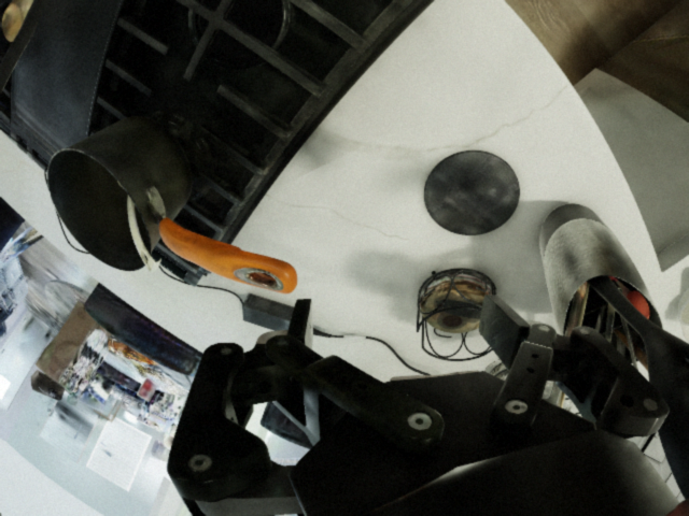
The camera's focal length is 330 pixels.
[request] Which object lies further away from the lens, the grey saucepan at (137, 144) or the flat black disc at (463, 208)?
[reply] The flat black disc
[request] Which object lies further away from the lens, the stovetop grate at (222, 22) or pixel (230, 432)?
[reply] The stovetop grate at (222, 22)
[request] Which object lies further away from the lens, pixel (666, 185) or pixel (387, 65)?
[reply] Pixel (666, 185)
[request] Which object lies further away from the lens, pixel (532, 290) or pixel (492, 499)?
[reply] Pixel (532, 290)
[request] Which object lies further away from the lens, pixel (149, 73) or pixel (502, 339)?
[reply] Pixel (149, 73)
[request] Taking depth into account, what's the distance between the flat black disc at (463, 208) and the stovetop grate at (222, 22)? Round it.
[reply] 0.32 metres
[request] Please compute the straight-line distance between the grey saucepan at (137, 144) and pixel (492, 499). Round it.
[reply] 0.38 metres
